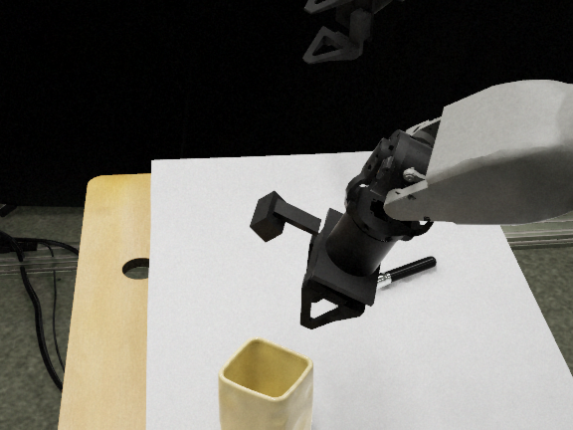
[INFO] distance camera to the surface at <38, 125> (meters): 2.40
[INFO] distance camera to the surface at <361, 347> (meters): 1.23
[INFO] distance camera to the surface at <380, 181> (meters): 0.90
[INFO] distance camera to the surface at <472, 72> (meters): 2.44
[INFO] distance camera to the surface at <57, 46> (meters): 2.27
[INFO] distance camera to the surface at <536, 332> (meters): 1.25
